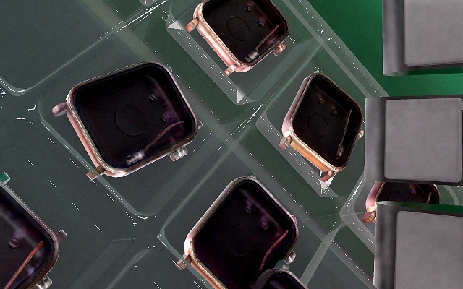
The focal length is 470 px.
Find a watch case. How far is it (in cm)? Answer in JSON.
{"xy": [134, 131], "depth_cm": 18.0}
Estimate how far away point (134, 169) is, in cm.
16.7
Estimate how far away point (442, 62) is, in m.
0.143
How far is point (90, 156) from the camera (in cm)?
16.4
